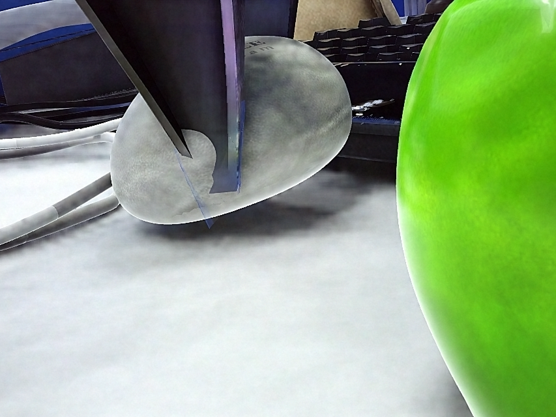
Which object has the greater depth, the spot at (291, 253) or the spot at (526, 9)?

The spot at (291, 253) sits farther back.

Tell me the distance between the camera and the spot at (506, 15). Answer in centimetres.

The camera is 10.7 cm from the spot at (506, 15).

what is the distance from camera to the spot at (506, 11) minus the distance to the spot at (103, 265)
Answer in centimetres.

Just about -14.9 cm.

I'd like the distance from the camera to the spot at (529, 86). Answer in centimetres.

The camera is 10.0 cm from the spot at (529, 86).

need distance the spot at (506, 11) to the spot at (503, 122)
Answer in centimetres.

Just about 1.4 cm.

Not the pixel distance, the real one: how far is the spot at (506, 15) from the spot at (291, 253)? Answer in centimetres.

Just about 15.0 cm.

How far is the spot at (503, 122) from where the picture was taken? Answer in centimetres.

It's 10.2 cm away.

